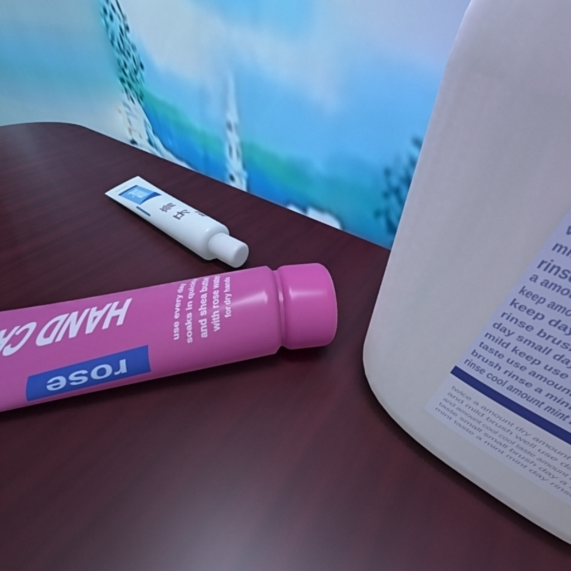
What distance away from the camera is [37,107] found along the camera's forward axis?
353 mm

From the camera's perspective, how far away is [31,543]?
0.238 ft

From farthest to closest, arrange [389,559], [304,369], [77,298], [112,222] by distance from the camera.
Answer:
[112,222], [77,298], [304,369], [389,559]

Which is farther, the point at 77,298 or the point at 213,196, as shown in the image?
the point at 213,196

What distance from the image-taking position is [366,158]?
0.534ft

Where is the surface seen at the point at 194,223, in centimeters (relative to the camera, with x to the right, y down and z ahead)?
(-4.1, -2.8, 14.2)

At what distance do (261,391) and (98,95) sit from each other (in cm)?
34.4

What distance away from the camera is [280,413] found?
0.316 feet

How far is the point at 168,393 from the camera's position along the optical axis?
0.327ft

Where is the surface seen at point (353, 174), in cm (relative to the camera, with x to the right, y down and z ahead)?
(3.7, -6.1, 17.2)

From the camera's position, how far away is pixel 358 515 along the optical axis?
0.257 feet

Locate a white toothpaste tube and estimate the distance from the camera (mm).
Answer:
(128, 195), 176 mm

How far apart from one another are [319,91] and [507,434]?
16.2 cm

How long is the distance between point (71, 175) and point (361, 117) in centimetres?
18.6

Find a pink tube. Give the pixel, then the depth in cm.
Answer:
[194,331], 9.0 cm

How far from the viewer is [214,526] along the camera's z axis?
0.08 metres

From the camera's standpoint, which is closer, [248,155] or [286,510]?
[286,510]

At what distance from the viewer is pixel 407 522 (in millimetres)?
78

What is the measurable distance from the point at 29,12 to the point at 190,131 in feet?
0.68
